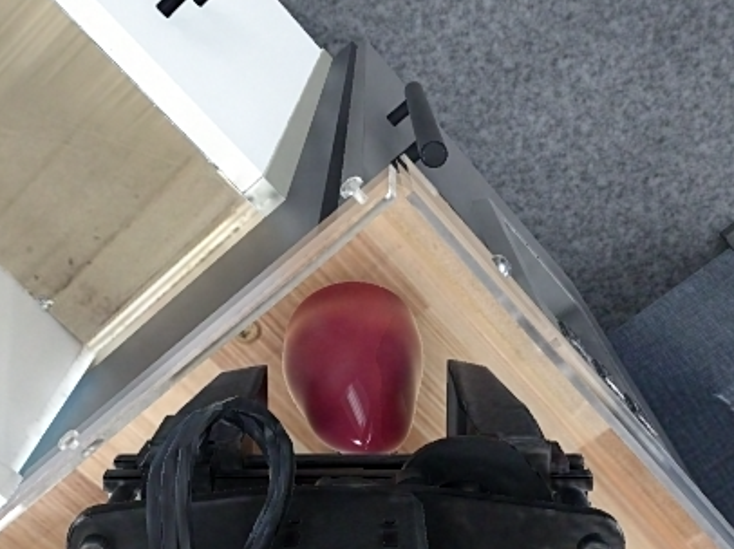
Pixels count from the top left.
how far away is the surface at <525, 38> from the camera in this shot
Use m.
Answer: 0.781m
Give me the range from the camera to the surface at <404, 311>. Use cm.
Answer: 22.3cm
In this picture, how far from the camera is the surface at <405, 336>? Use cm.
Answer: 21.4cm
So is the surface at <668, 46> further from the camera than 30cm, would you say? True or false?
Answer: true
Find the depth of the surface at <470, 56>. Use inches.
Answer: 31.0in
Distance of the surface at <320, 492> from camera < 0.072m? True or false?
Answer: false
